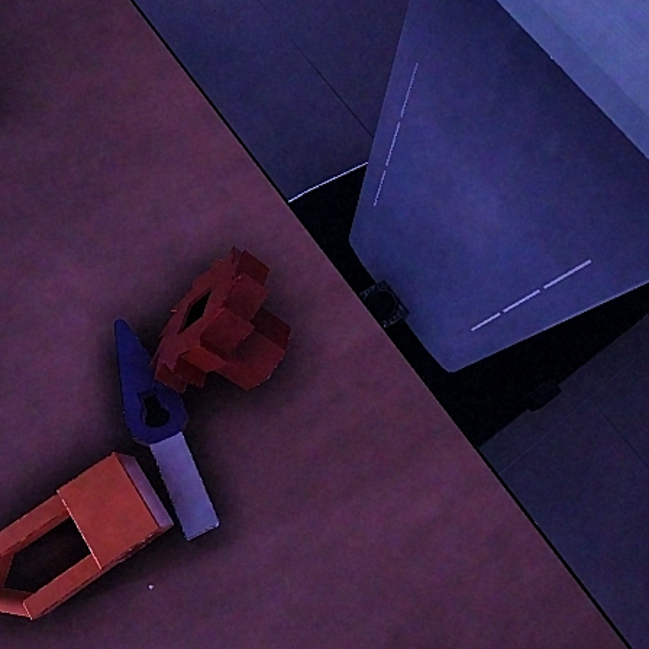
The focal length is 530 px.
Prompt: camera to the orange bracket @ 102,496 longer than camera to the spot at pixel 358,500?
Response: No.

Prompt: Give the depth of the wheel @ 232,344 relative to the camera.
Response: 0.117 m.

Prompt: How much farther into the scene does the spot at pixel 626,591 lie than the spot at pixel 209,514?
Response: It's 0.777 m farther away.

